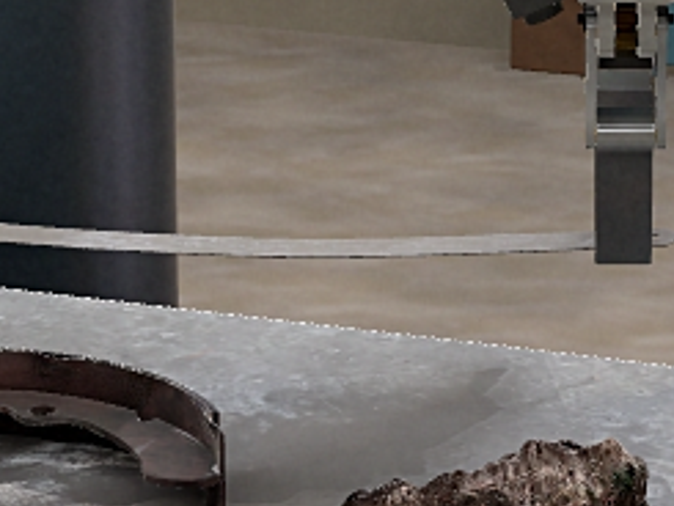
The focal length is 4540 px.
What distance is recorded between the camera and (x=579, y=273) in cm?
377.3

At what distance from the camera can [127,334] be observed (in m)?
2.05

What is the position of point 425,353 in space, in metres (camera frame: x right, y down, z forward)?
(0.039, 0.045, 2.030)

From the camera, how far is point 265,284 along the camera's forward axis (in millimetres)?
3747

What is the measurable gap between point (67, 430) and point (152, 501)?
0.08 meters

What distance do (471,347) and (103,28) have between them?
291mm

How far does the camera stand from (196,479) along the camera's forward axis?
1827mm

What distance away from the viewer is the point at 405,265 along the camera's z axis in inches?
149.35

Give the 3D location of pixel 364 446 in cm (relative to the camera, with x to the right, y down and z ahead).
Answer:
(1.2, 8.2, 191.9)

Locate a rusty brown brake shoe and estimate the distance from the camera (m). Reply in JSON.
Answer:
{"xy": [45, 408], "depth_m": 1.909}

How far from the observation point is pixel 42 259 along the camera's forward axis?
2237 mm

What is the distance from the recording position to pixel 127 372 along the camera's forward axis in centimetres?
189.9

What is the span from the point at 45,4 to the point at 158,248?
30.4 centimetres

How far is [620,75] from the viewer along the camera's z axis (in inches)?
76.23

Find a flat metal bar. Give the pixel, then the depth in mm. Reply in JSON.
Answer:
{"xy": [56, 235], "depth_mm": 1936}
